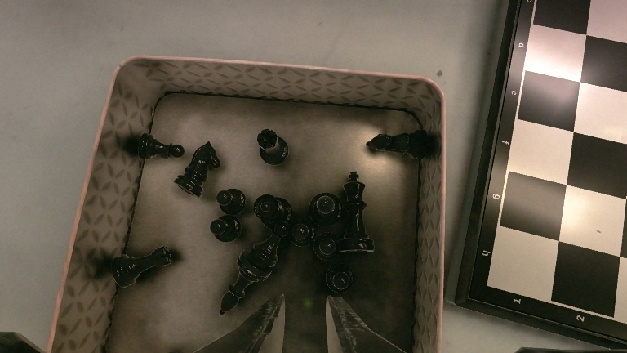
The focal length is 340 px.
- What's the camera depth reading for the black chessman at <403, 145>? Reply in plain English.
- The camera is 19.5 centimetres from the black chessman at <403, 145>.
- what is distance of the surface at <429, 82> to the camera
Reply in plain English.
- Its depth is about 17.0 centimetres.
- If I'm looking through this camera, how far away is the surface at <472, 261>? Reply in plain English.
- Estimated at 18.4 centimetres.
- Looking at this photo, what's the depth of the surface at <220, 315>? Reply in plain English.
- That's 19.5 centimetres.
